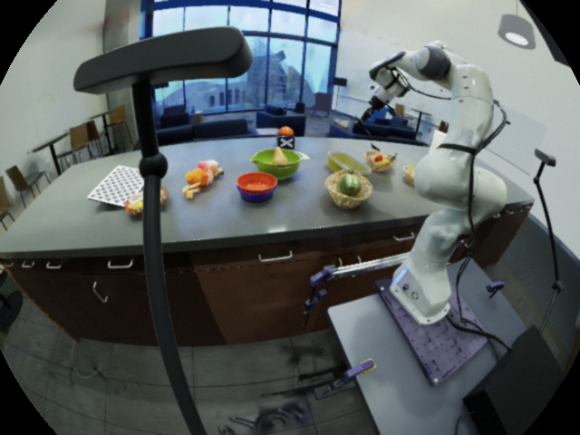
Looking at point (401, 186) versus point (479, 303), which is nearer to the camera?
point (479, 303)

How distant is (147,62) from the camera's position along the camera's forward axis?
0.333ft

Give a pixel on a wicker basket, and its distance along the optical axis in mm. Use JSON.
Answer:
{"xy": [352, 202], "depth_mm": 684}

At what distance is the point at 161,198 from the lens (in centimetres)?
65.3

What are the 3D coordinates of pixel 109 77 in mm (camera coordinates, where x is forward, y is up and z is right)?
(103, 108, -140)

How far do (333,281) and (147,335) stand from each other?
1014mm

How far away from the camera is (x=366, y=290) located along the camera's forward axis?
1000 millimetres

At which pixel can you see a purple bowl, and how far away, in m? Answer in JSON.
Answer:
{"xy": [243, 195], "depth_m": 0.706}

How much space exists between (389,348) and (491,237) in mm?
1519

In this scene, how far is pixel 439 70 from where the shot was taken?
355 millimetres

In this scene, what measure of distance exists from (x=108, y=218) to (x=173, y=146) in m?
0.781

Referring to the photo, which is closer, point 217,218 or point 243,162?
point 217,218

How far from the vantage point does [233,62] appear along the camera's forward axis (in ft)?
0.352

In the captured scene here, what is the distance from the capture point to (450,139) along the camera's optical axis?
1.162ft

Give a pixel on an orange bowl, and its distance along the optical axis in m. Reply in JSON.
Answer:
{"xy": [258, 186], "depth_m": 0.791}

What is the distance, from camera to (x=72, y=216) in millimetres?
595

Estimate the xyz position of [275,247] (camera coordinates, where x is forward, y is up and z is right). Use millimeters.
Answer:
(679, -95, -44)

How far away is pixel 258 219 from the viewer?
2.158 feet

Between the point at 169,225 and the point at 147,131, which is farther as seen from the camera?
the point at 169,225

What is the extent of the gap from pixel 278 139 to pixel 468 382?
4.285 ft
